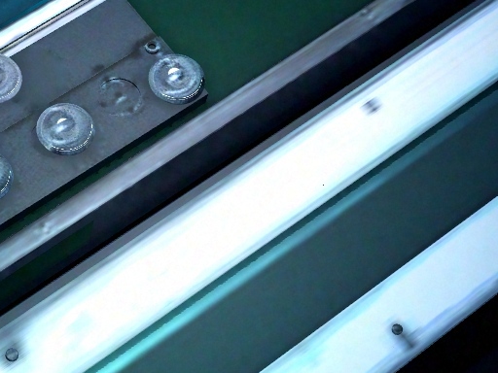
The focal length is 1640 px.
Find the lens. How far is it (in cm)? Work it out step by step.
Pixel: (184, 71)
Opposite edges: (149, 79), (205, 79)
Size in the image = 205 - 149 = 56 px
True size ≈ 3.8 cm
Distance = focal length · true size / size in the image = 1640 · 3.8 / 56 = 111.3 cm
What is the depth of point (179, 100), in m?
1.088
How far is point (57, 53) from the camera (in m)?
1.105
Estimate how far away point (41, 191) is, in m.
1.054
